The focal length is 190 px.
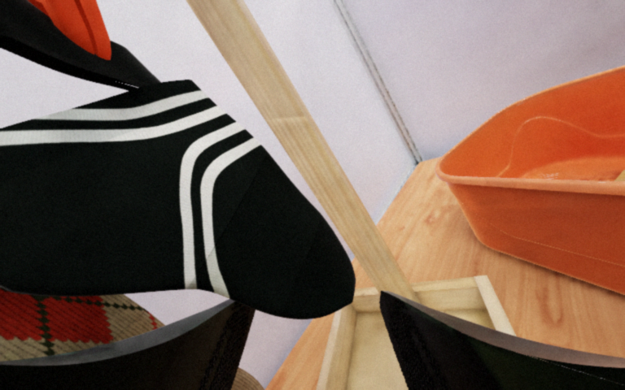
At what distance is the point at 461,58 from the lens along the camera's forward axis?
22.69 inches

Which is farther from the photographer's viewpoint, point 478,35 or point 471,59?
point 471,59

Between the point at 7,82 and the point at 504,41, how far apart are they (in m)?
0.992

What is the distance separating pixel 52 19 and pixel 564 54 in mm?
860

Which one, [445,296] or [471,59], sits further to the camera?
[471,59]

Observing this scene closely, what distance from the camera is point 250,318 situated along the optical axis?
10.4cm

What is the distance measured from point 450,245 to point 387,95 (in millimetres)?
605

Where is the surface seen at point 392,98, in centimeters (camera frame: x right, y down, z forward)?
(32.3, -38.8, 76.2)

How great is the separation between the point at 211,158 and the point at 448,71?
2.662ft

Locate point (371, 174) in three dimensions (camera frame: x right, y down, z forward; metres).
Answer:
(0.205, -0.072, 0.658)

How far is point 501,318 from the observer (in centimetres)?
21.2

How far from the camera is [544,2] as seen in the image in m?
0.440

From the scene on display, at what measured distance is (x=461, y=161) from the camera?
35.4 cm

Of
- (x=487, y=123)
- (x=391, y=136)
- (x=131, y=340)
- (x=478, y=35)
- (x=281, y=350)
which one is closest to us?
(x=131, y=340)

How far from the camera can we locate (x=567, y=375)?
32 millimetres

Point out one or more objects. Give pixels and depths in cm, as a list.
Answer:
- black sock [153,147]: 7.6 cm

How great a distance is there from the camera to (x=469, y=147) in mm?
356

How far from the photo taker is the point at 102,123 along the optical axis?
0.072 m
